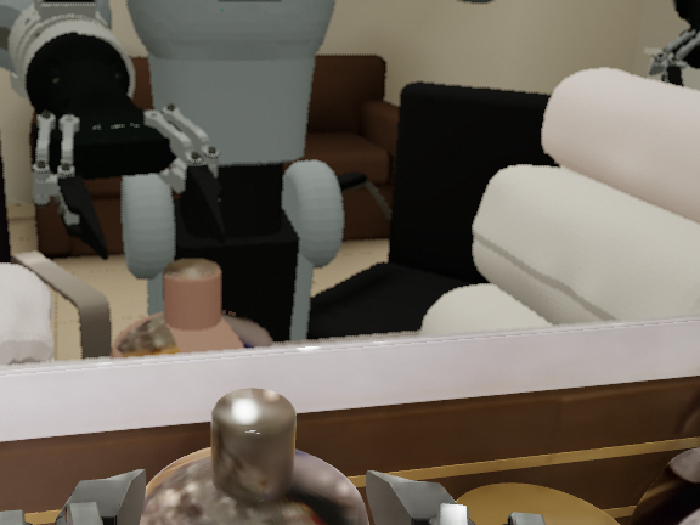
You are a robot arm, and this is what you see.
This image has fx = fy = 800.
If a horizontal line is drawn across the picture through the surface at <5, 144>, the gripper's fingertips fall below it.
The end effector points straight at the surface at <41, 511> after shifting 8.6 cm left and 4.8 cm down.
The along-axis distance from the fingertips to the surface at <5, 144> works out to 5.7 cm.
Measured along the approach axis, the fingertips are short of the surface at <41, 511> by 10.5 cm.
